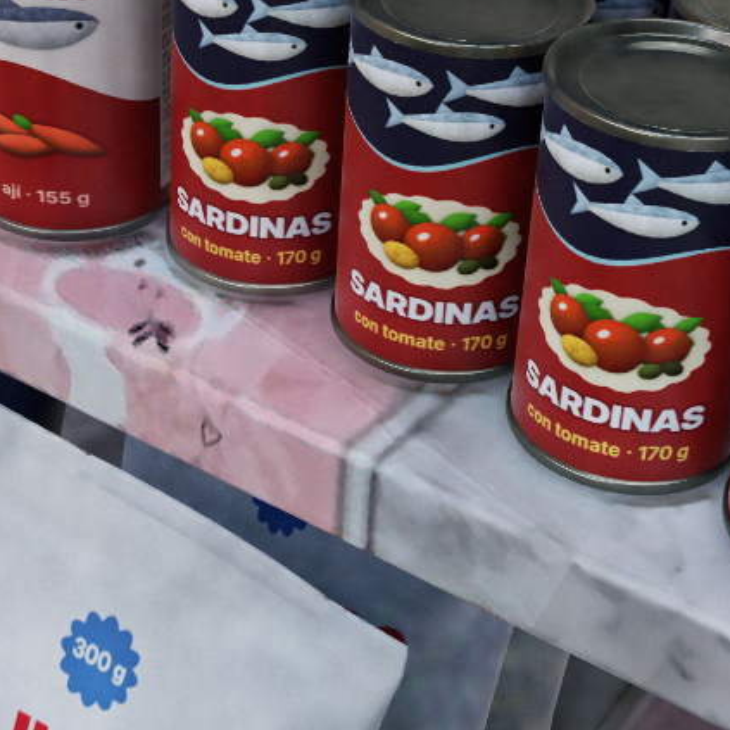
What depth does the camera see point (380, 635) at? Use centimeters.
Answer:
approx. 56.0 centimeters
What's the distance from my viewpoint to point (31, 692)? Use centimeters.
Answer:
approx. 62.8 centimeters
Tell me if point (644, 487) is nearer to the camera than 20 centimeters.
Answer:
nope
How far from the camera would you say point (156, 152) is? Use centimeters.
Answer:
approx. 46.3 centimeters
